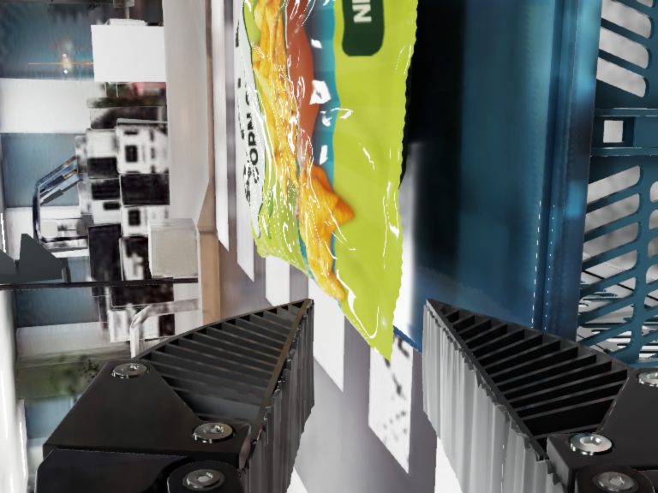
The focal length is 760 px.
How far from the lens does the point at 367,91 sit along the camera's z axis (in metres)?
0.264

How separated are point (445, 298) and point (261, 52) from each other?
0.144 meters

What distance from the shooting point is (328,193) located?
28.2 centimetres

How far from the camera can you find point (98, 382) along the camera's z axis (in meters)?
0.111

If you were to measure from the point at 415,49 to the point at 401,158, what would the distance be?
2.89 inches

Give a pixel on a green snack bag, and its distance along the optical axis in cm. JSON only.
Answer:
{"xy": [314, 103], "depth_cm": 28.8}

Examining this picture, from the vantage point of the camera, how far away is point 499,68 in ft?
0.802

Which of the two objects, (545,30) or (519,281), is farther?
(519,281)

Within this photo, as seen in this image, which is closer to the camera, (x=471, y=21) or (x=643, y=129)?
(x=643, y=129)

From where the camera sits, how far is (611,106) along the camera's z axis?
23.6 cm

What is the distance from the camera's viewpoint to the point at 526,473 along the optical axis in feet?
0.329

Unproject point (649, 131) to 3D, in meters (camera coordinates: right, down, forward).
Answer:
(0.100, -0.036, 0.238)

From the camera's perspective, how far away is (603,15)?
1.477 feet

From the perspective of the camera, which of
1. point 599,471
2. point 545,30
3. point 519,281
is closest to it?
point 599,471

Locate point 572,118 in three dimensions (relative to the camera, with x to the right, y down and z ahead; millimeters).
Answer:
(71, -37, 221)

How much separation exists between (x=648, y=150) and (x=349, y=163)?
9.8cm

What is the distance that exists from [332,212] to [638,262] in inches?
4.16

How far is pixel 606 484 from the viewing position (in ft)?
0.272
